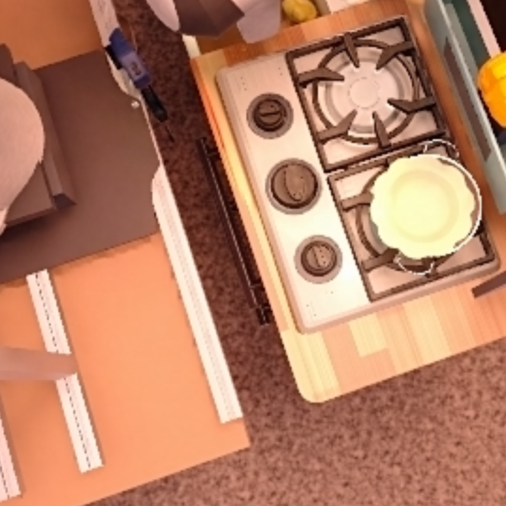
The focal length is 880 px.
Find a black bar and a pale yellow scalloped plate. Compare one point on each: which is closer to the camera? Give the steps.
Black bar: at (234, 234), depth: about 97.1 cm
Pale yellow scalloped plate: at (420, 198), depth: about 83.4 cm
Comparison: 83.4 < 97.1
Closer to the camera: pale yellow scalloped plate
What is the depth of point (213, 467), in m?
1.38
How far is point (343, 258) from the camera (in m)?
0.90
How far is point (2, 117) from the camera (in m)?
0.76
